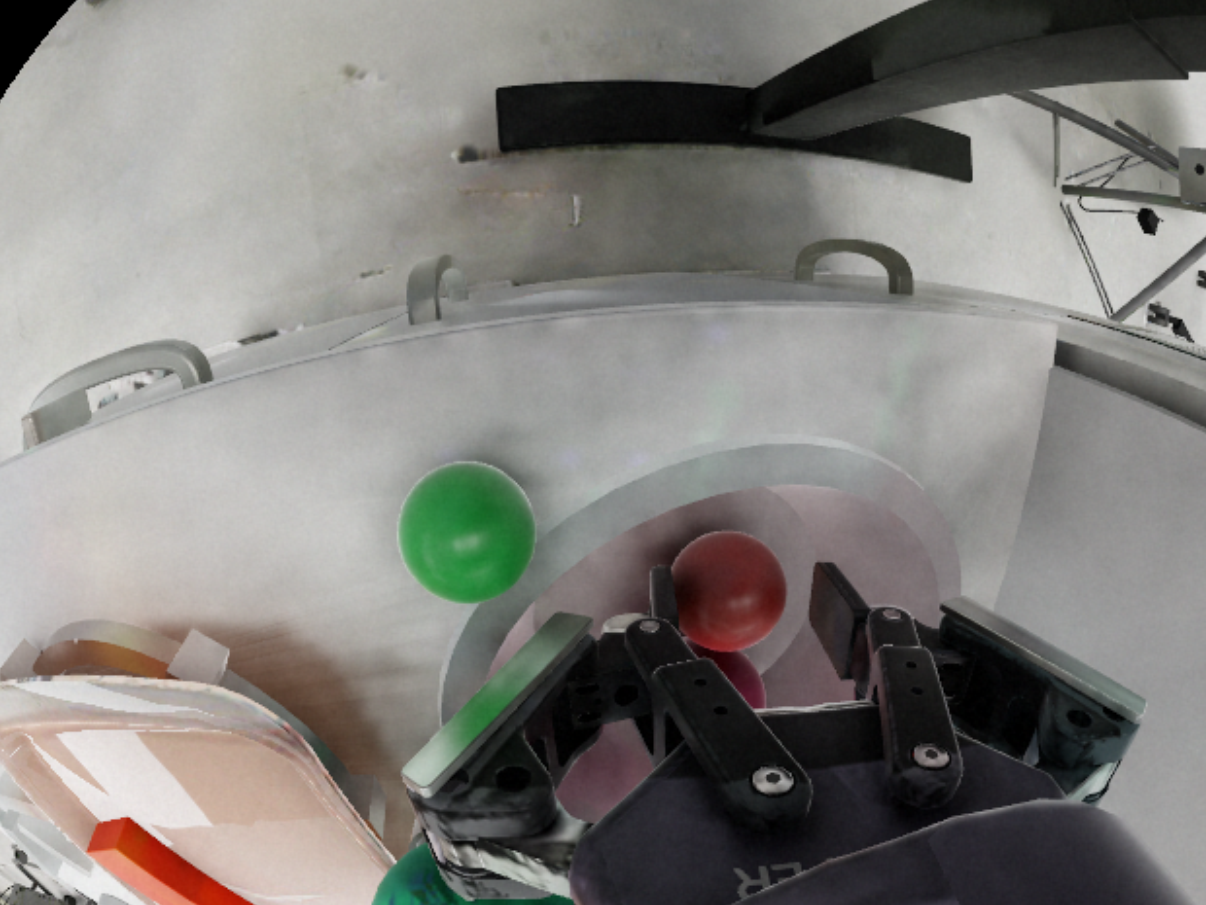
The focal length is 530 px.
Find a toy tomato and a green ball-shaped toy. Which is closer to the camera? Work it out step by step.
Toy tomato: pixel (728, 600), depth ≈ 15.4 cm
Green ball-shaped toy: pixel (461, 540), depth ≈ 8.7 cm
Depths: 8.7 < 15.4
Closer: green ball-shaped toy
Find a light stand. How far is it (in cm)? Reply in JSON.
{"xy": [1129, 306], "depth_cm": 55.3}
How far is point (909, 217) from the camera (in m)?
0.58
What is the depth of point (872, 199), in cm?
55.8
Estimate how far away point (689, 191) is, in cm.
51.3
